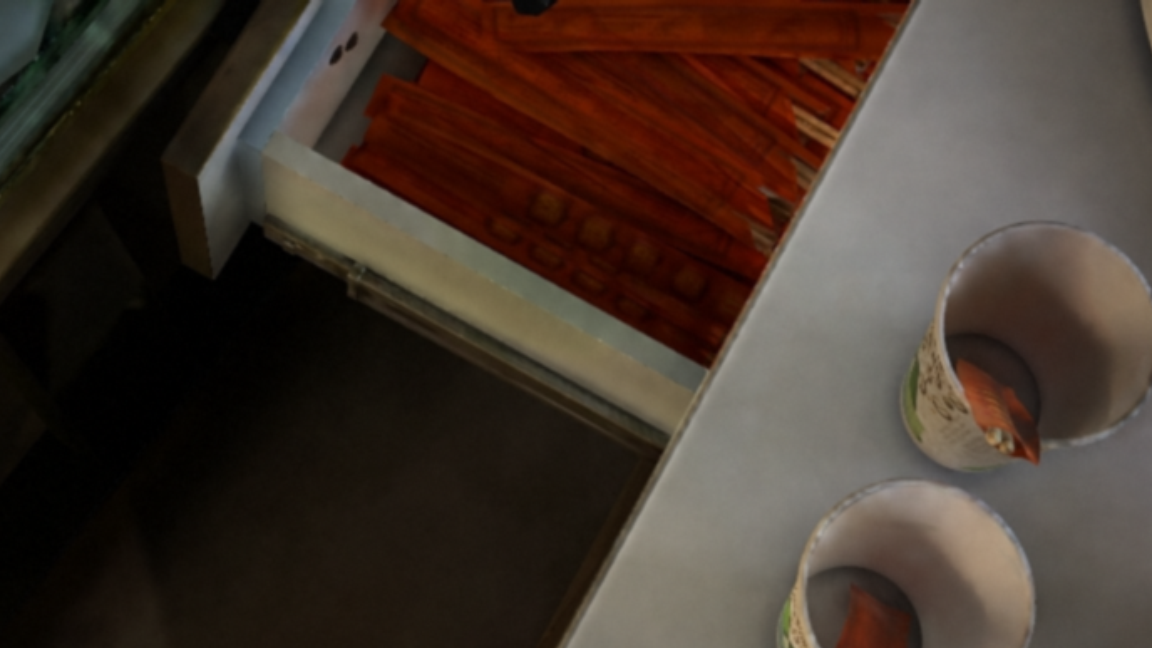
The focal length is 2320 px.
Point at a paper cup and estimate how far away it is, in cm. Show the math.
Pixel: (931, 576)
Edge pixels: (797, 579), (1034, 616)
Size in pixels = √((1034 − 797)² + (616 − 579)²) = 240 px
True size ≈ 9.0 cm
Depth = focal length × true size ÷ size in pixels = 2320 × 9.0 ÷ 240 = 87.0 cm
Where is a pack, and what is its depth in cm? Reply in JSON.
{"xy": [839, 113], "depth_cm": 116.8}
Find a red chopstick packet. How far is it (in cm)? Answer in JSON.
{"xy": [998, 412], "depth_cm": 83.0}
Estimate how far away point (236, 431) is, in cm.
183.8
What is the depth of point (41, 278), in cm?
151.8
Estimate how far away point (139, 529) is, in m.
1.811
